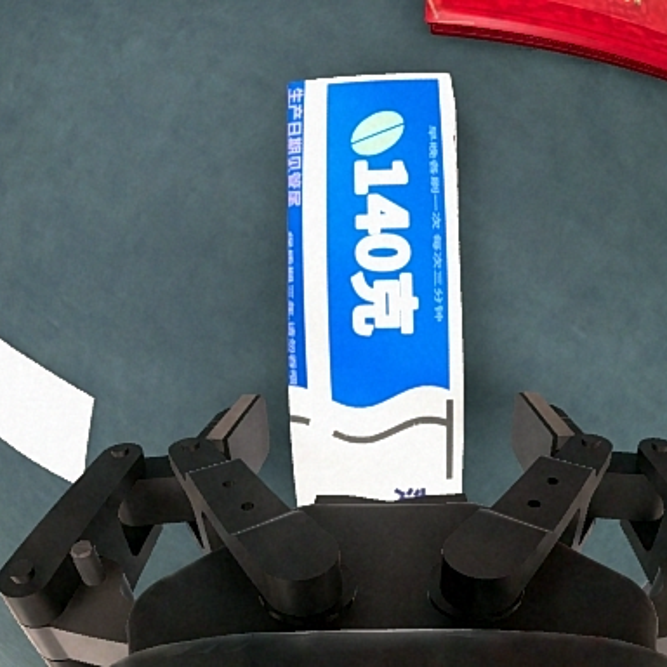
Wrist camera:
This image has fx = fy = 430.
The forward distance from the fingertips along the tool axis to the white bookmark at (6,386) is 0.028 metres.
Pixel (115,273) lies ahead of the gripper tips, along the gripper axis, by 0.030 metres.
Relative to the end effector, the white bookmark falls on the left.
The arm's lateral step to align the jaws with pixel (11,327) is 0.207 metres to the left.
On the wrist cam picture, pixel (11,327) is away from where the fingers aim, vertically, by 0.026 metres up.
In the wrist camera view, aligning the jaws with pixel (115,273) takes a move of 0.124 metres to the left and 0.051 metres up.
